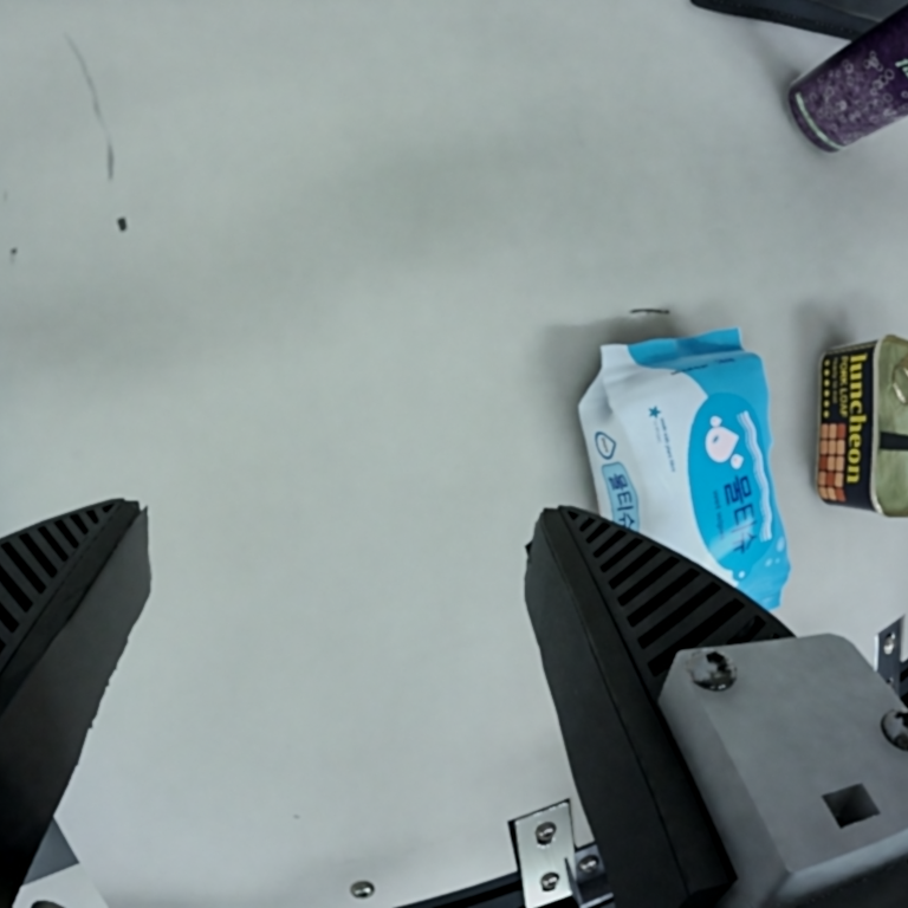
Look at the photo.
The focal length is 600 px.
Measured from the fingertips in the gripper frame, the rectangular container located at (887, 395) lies 276 mm to the right, 0 mm up and 130 mm forward.
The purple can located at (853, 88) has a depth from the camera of 235 mm.
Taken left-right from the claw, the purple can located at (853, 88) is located 276 mm to the right.
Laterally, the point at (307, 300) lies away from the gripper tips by 26 mm to the left.
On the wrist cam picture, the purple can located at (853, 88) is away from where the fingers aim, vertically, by 173 mm up.
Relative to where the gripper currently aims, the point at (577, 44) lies 113 mm to the right and 173 mm up.
